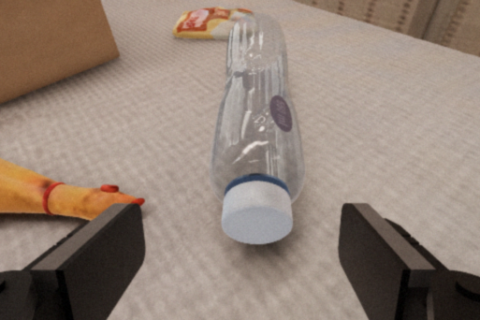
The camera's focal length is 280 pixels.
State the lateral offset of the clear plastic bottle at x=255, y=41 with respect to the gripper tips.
right: 6 millimetres
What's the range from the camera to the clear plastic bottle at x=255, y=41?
approximately 230 millimetres
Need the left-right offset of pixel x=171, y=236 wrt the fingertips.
left: 46 millimetres
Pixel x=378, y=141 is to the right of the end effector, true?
yep
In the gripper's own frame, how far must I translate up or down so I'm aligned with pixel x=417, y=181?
down: 18 millimetres
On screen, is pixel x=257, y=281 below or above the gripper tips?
below
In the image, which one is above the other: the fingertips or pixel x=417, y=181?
pixel x=417, y=181
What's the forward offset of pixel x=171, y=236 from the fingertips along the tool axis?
approximately 70 millimetres
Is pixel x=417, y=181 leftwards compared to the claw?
nope
